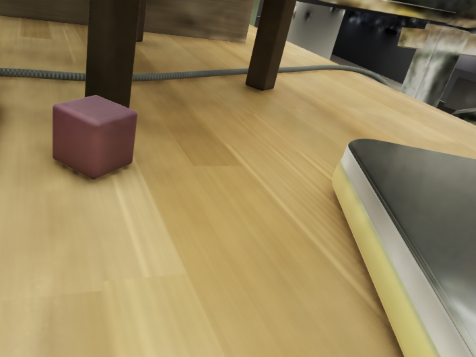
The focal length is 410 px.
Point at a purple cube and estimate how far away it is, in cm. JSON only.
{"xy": [87, 139], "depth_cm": 16.2}
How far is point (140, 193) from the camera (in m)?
0.168
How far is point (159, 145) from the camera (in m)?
0.213
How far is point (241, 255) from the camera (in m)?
0.143
